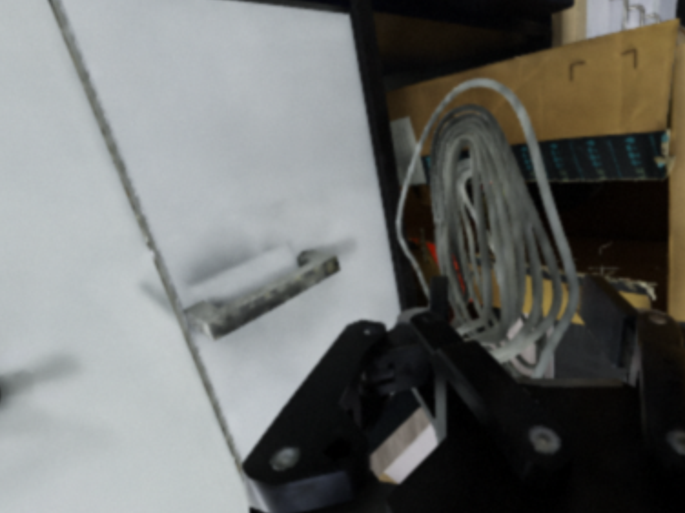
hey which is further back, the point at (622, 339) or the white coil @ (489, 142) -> The white coil @ (489, 142)
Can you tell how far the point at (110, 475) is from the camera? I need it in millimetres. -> About 237 mm
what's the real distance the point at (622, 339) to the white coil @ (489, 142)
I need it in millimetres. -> About 86 mm
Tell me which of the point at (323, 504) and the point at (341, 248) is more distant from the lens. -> The point at (341, 248)
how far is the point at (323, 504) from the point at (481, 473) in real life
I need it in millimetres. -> About 30 mm
